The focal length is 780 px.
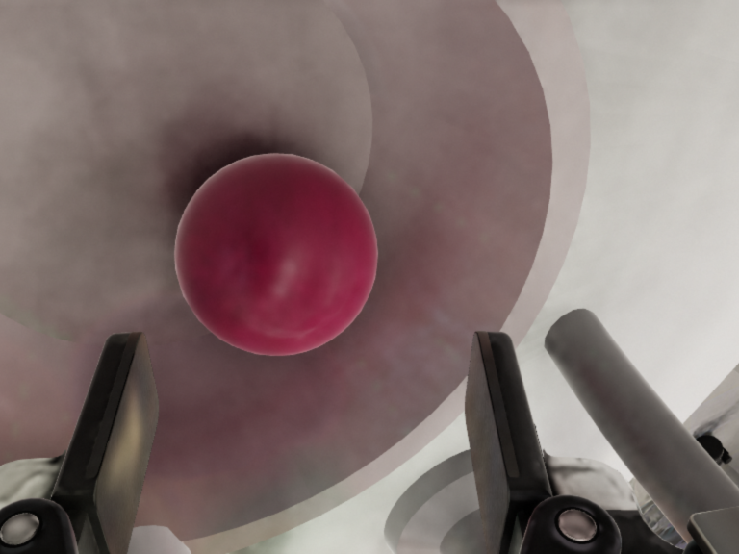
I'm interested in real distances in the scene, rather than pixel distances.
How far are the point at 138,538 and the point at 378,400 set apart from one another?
7.1 cm

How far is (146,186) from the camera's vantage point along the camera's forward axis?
19.5 centimetres

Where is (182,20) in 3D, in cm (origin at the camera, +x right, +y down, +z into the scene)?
(-4.2, -5.8, 17.4)

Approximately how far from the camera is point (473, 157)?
7.51 inches

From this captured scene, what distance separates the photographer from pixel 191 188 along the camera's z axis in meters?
0.201

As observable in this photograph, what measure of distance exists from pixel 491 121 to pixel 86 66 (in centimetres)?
9.1

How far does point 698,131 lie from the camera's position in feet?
0.641

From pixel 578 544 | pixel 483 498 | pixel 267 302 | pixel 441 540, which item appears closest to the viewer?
pixel 578 544

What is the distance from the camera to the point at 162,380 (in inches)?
8.61

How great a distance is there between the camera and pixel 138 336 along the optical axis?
0.135 m

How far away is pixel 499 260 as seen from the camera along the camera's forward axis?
19.7 cm

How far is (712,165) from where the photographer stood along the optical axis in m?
0.206

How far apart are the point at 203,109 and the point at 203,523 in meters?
0.105

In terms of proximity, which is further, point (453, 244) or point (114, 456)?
point (453, 244)

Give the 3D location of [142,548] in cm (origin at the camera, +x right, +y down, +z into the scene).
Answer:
(-5.4, 6.5, 18.4)

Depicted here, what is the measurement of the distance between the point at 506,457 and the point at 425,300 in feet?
0.331
